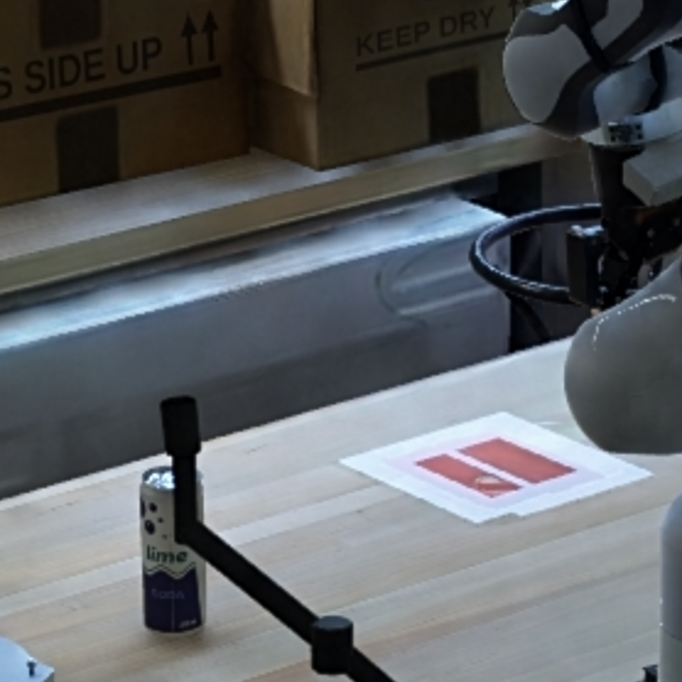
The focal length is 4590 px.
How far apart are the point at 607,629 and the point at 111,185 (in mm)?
1326

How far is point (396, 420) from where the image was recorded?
4242 millimetres

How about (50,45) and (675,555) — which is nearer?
(675,555)

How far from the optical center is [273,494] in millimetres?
4071

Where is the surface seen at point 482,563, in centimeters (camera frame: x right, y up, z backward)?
(12.0, -18.9, -391.2)

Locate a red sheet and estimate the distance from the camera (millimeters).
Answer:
(548, 462), 4129 millimeters

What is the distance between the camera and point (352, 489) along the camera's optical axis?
13.383 ft

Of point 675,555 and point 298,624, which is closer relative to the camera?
point 298,624

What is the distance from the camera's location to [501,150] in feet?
16.70

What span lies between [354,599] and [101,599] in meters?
0.21

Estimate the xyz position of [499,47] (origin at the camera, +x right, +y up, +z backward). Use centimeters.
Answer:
(17.5, 32.5, -508.5)

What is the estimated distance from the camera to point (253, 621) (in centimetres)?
379.9

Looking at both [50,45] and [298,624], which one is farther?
[50,45]

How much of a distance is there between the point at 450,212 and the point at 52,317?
0.54 m

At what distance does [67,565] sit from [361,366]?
1.10m

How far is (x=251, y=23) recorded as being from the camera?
197.29 inches

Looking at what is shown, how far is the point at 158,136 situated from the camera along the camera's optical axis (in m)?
4.97

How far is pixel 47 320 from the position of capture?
15.578ft
